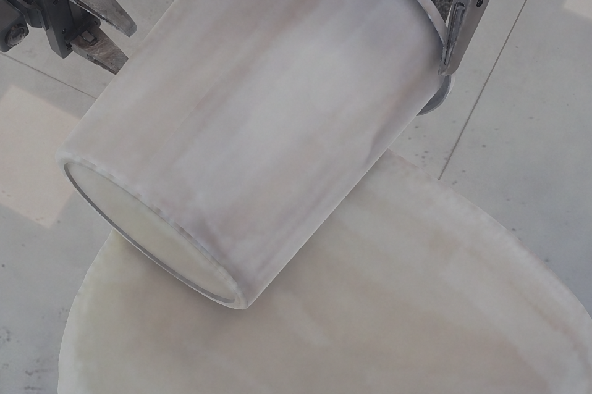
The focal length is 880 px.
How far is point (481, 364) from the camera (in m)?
0.71
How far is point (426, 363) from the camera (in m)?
0.71
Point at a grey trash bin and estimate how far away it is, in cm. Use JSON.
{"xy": [309, 83], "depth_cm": 59.8}
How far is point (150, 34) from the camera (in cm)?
65.3
